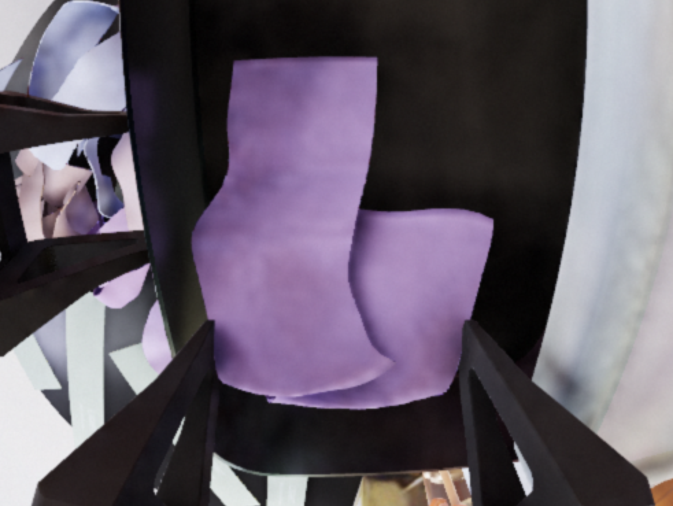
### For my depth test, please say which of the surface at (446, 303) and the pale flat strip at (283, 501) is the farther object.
pale flat strip at (283, 501)

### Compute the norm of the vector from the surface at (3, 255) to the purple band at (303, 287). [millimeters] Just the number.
127

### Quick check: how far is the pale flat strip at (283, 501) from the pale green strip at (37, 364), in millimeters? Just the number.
370

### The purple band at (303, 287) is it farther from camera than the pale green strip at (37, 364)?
No

